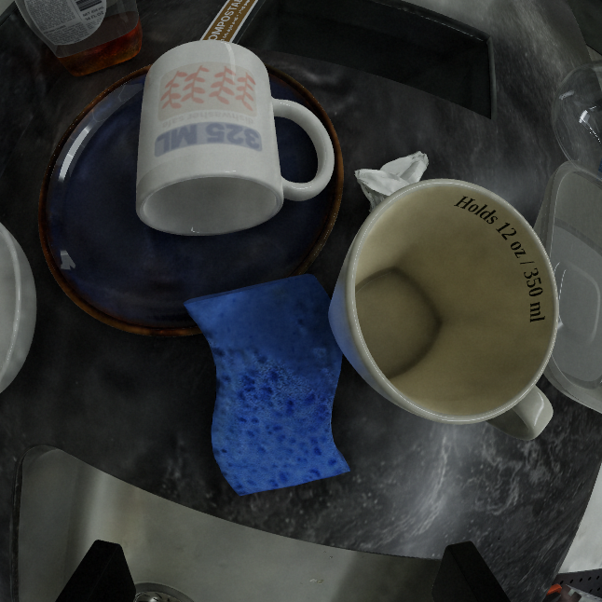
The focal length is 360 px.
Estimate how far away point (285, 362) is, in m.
0.178
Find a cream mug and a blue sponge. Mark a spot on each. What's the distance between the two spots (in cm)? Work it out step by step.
Cream mug: pixel (437, 253), depth ≈ 18.0 cm
Blue sponge: pixel (251, 444), depth ≈ 18.2 cm
Difference in the image plane ≈ 14.5 cm
Depth difference = 18.2 − 18.0 = 0.2 cm
Straight-line distance = √(difference in the image plane² + depth difference²) = √(14.5² + 0.2²) = 14.5 cm
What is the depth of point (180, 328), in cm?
20.0
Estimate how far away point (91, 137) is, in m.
0.230
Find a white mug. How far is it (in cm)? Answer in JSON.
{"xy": [196, 111], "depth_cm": 14.9}
